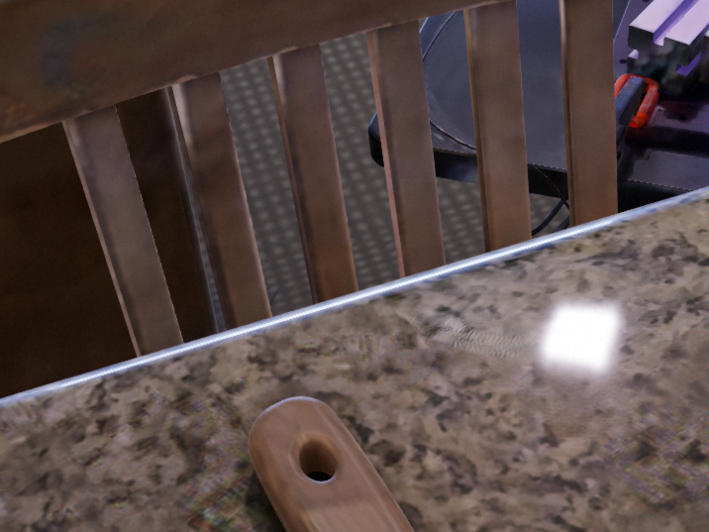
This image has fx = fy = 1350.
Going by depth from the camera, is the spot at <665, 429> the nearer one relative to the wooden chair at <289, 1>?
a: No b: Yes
b

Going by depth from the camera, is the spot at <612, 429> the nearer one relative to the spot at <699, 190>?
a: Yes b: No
a

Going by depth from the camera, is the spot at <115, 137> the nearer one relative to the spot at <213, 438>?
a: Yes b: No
b

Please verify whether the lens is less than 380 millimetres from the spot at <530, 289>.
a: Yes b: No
b

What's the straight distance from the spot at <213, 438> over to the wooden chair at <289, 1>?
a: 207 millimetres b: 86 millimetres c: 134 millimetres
a

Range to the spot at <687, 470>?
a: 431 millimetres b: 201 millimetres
a

